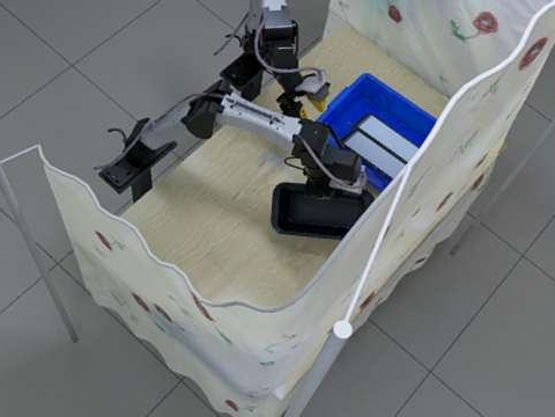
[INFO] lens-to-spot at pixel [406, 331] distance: 2.6 m
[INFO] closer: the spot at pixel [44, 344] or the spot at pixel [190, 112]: the spot at pixel [190, 112]
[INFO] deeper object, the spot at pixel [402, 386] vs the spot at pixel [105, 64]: the spot at pixel [105, 64]
